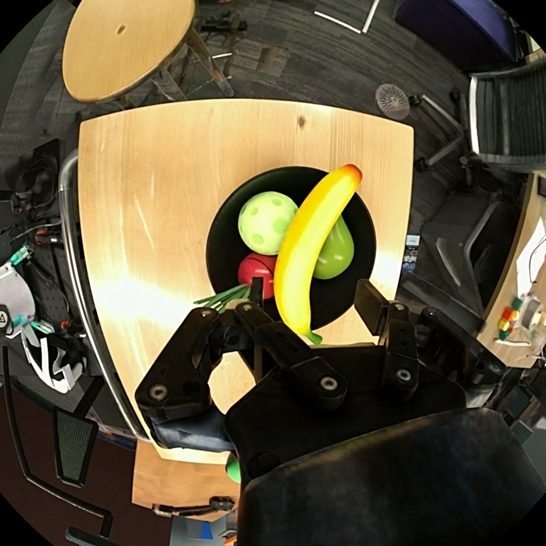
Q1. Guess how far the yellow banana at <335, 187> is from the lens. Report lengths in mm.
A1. 179

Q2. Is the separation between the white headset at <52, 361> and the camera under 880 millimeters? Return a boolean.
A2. True

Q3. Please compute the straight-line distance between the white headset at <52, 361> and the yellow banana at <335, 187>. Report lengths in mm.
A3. 721

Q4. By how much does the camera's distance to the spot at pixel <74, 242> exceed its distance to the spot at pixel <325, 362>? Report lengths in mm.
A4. 212

